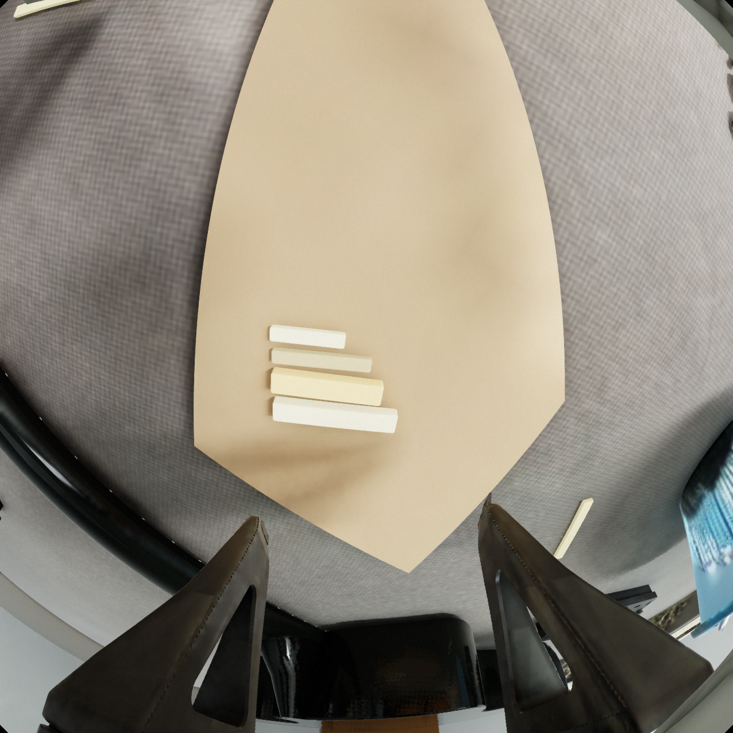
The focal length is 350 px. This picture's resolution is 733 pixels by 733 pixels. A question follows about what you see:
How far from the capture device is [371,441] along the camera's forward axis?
136mm

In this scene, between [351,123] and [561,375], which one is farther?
[561,375]

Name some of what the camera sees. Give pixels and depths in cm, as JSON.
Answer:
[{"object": "white nut", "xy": [355, 418], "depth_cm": 12.4}, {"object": "cream saddle", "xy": [584, 508], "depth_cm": 18.8}]

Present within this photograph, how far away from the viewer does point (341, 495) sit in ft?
0.496

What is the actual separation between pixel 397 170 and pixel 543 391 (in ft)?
0.318

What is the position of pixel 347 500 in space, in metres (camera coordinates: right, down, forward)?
(-0.008, 0.061, 0.153)

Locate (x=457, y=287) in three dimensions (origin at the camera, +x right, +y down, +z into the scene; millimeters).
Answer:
(29, -25, 107)

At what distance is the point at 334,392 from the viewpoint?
0.118 metres

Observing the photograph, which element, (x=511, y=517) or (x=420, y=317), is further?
(x=420, y=317)

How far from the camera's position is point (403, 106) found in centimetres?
8.0

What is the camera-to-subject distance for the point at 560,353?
11.9 cm

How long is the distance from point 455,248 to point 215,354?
0.087m

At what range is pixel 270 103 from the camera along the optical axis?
78mm

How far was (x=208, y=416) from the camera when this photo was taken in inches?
5.08

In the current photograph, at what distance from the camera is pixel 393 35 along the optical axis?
0.225 feet

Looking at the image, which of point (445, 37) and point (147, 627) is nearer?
point (147, 627)

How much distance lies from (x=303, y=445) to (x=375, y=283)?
70 millimetres

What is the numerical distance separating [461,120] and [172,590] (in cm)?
29.9
